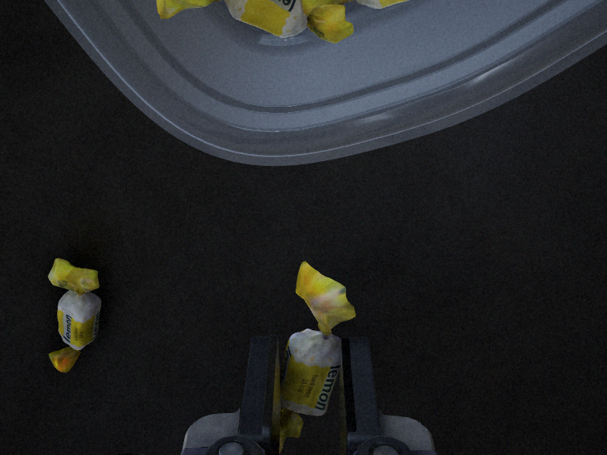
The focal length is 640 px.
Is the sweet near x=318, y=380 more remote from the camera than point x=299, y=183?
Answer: No
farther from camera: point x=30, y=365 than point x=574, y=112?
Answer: Yes
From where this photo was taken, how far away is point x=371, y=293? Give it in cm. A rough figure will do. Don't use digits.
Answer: Twenty-five centimetres
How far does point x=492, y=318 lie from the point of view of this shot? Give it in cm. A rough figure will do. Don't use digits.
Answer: Twenty-six centimetres
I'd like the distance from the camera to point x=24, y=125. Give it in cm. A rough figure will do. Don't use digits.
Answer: Twenty-two centimetres
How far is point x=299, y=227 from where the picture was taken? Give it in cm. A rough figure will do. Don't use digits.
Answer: Twenty-four centimetres
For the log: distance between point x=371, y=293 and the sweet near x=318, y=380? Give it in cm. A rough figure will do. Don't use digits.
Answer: Nine centimetres
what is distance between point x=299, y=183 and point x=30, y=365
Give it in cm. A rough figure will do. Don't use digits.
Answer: Fourteen centimetres
